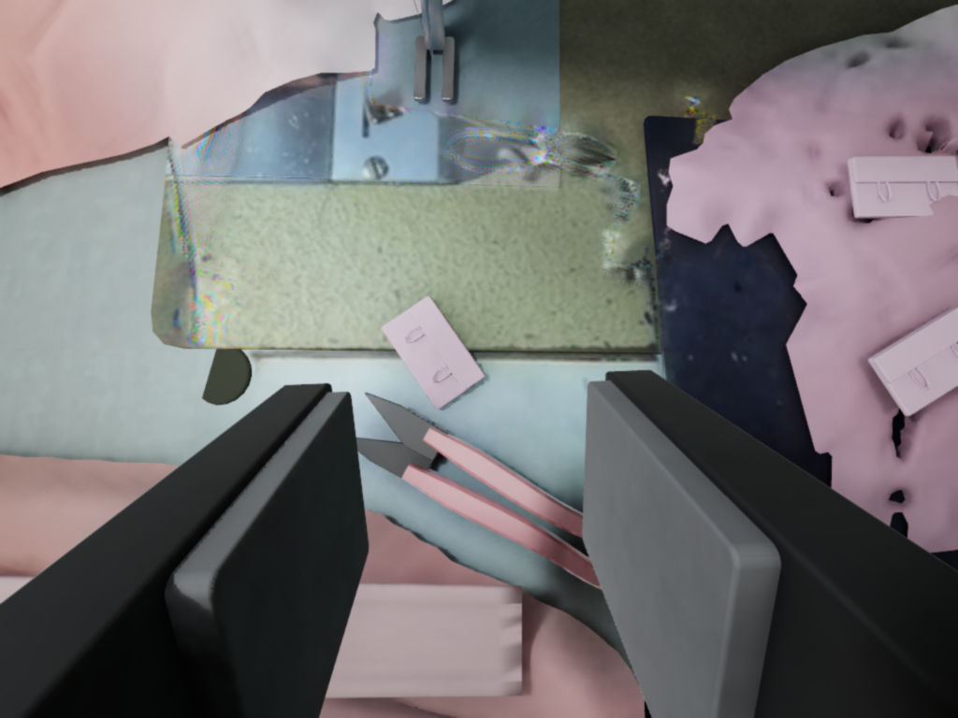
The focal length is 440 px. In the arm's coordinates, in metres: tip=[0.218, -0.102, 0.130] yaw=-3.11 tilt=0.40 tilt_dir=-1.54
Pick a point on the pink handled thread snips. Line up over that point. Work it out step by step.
Pink handled thread snips: pixel (413, 439)
Spot straight below the gripper: (471, 439)
Gap right in the picture ≈ -0.018 m
Gap up in the picture ≈ 0.002 m
Picture right, in the arm's axes = (cos(yaw), sin(yaw)) = (cos(-3.11), sin(-3.11)) = (-1.000, -0.032)
Picture up, in the arm's axes = (-sin(yaw), cos(yaw)) = (0.032, -1.000)
Move = gap right * picture right + gap up * picture up = -0.018 * (-1.000, -0.032) + 0.002 * (0.032, -1.000) = (0.018, -0.001) m
Target = tip + move = (0.218, -0.102) + (0.018, -0.001) = (0.236, -0.103) m
Length of the move = sqrt(0.018^2 + (-0.001)^2) = 0.018 m
Lined up before moving (within 0.02 m)? 0.018 < 0.02, so yes
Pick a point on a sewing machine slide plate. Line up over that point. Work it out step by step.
Sewing machine slide plate: pixel (272, 143)
Spot straight below the gripper: (471, 439)
Gap right in the picture ≈ -0.067 m
Gap up in the picture ≈ 0.107 m
Picture right, in the arm's axes = (cos(yaw), sin(yaw)) = (cos(-3.11), sin(-3.11)) = (-1.000, -0.032)
Picture up, in the arm's axes = (-sin(yaw), cos(yaw)) = (0.032, -1.000)
Move = gap right * picture right + gap up * picture up = -0.067 * (-1.000, -0.032) + 0.107 * (0.032, -1.000) = (0.070, -0.105) m
Target = tip + move = (0.218, -0.102) + (0.070, -0.105) = (0.288, -0.207) m
Length of the move = sqrt(0.070^2 + (-0.105)^2) = 0.126 m
Lined up before moving (within 0.02 m)? 0.126 >= 0.02, so no
